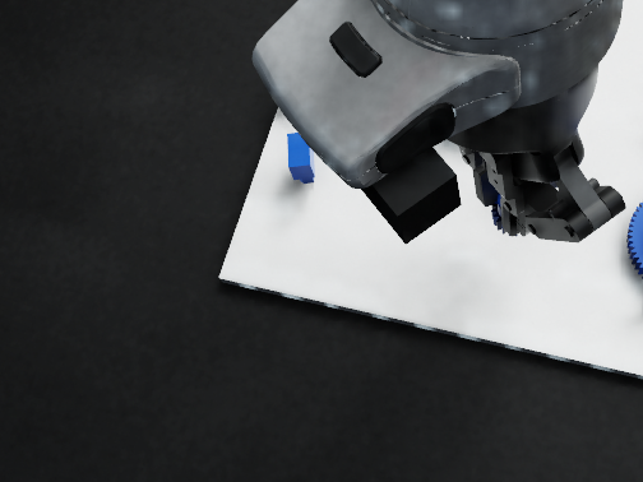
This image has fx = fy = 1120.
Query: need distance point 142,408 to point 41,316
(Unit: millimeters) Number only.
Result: 84
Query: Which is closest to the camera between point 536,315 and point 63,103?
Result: point 536,315
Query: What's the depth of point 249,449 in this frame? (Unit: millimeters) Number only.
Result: 585
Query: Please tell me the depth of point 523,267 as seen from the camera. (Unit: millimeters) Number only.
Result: 594
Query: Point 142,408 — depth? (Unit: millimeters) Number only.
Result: 604
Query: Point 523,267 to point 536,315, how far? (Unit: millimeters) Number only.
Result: 28
